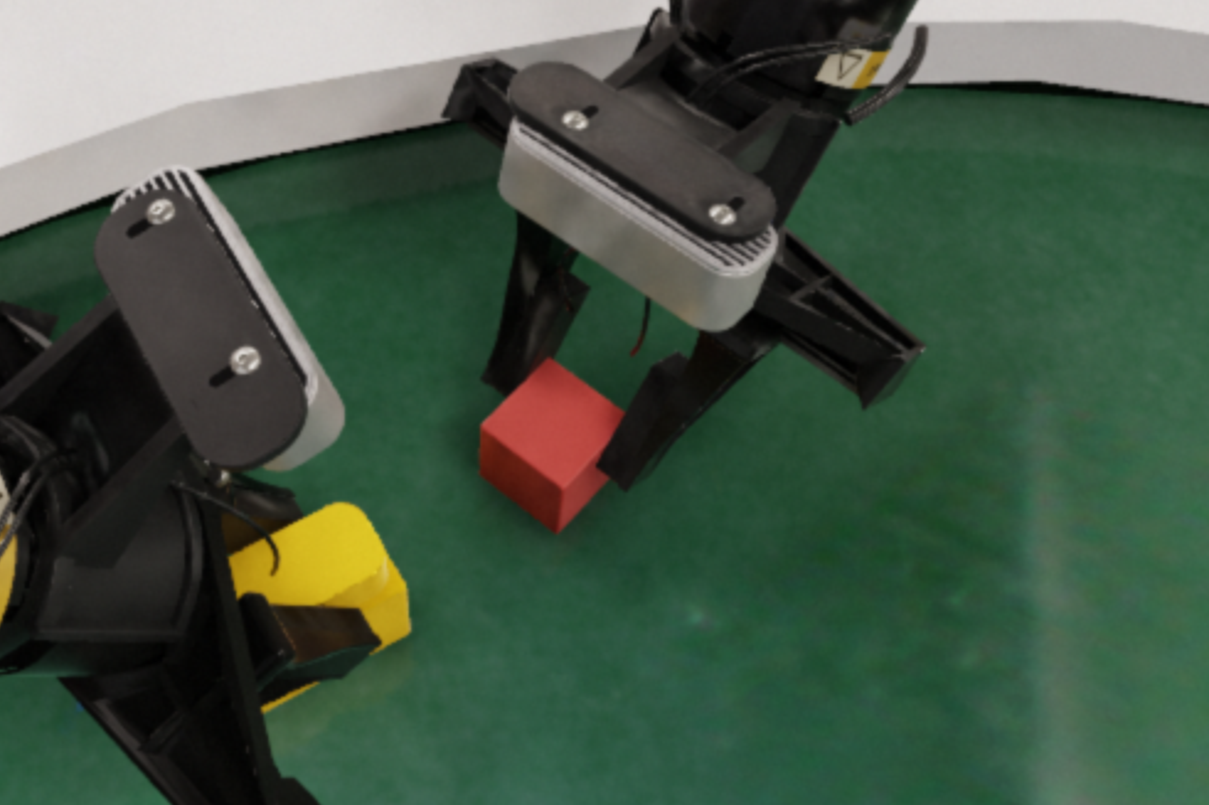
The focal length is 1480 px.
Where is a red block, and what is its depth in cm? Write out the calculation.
Pixel: (542, 414)
Edge pixels: (509, 496), (593, 390)
Size in pixels = sqrt((593 - 509)^2 + (496 - 390)^2) = 135 px
Physical size: about 4.7 cm
Depth = focal length * physical size / size in pixels = 1480 * 4.7 / 135 = 51.5 cm
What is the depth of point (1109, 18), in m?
0.555
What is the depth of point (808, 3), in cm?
38.0
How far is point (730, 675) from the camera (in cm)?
48.1
